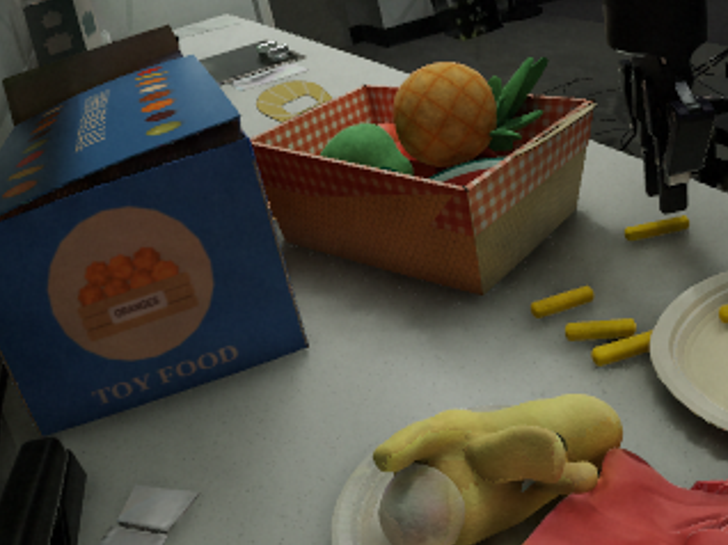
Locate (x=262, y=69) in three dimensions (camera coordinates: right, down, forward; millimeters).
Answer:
(-195, -381, 1309)

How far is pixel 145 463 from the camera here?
43.0cm

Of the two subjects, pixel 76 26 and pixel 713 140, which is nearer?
pixel 713 140

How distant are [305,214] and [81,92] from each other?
0.832ft

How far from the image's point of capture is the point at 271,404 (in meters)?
0.461

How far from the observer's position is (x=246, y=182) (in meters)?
0.442

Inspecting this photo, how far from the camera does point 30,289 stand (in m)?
0.422

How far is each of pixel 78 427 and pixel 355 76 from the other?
0.810 metres

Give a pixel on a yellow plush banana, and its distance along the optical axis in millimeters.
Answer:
(440, 477), 317 millimeters

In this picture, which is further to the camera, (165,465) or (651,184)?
(651,184)

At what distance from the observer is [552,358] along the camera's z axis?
44.0 cm

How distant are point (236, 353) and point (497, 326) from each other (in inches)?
7.06

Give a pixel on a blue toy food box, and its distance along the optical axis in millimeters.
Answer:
(111, 159), 414 millimeters

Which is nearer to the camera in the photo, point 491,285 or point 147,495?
point 147,495

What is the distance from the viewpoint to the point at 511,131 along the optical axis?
1.846 feet

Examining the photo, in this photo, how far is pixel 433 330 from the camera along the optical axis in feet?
1.623

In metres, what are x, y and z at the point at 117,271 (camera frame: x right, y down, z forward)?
(-0.155, 0.002, 0.436)

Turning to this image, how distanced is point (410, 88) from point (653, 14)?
0.211 metres

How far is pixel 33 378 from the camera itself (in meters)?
0.448
